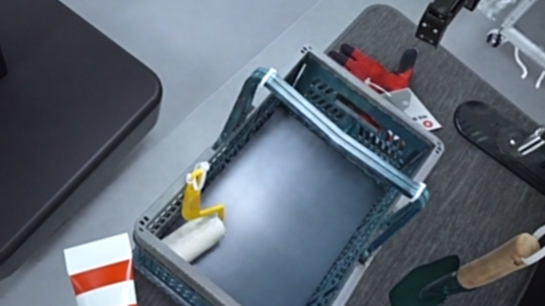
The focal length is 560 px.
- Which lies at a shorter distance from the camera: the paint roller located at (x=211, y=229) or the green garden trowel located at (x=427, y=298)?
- The green garden trowel
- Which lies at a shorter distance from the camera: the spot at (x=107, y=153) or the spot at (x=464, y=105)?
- The spot at (x=464, y=105)
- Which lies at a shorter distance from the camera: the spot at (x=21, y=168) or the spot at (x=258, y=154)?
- The spot at (x=258, y=154)
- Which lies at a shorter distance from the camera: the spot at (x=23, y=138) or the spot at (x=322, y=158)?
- The spot at (x=322, y=158)
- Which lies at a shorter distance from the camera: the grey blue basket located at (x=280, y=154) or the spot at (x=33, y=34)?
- The grey blue basket located at (x=280, y=154)
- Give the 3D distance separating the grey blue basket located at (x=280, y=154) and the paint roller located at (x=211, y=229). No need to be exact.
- 16cm
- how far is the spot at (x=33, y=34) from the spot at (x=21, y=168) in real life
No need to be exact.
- 32cm
